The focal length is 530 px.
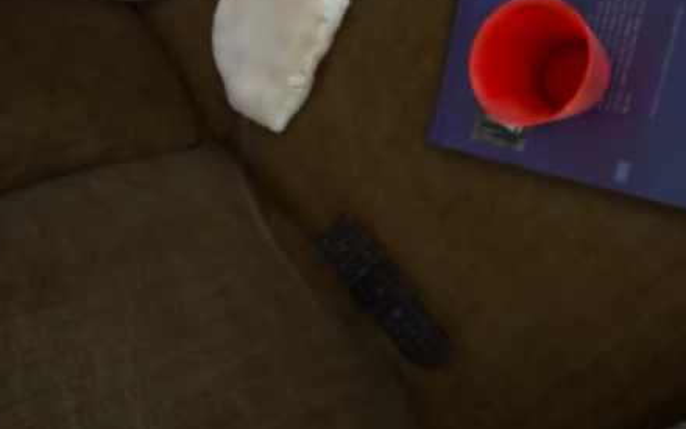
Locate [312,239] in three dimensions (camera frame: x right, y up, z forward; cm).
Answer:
(-3.2, -2.7, 60.7)

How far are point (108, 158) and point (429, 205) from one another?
375mm

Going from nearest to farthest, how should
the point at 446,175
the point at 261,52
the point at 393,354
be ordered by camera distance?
the point at 446,175 < the point at 393,354 < the point at 261,52

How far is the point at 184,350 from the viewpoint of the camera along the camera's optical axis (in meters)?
0.433

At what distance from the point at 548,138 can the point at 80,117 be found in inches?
20.23

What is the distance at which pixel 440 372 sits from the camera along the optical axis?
0.481 m

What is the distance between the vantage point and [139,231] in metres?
0.513

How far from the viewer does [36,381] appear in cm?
40.9

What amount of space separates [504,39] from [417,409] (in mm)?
316

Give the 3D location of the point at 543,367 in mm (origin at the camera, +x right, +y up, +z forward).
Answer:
(158, -120, 413)

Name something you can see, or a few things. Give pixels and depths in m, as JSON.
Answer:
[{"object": "red cup", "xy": [537, 66], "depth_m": 0.381}, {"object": "white cloth", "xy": [281, 27], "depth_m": 0.544}]

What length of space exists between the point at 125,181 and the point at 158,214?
0.084 metres

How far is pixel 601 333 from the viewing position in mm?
382

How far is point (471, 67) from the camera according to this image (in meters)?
0.335

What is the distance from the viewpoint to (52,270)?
1.540 feet

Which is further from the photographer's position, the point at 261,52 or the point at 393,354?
the point at 261,52

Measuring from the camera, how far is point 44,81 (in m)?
0.620

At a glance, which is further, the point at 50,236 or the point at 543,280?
the point at 50,236
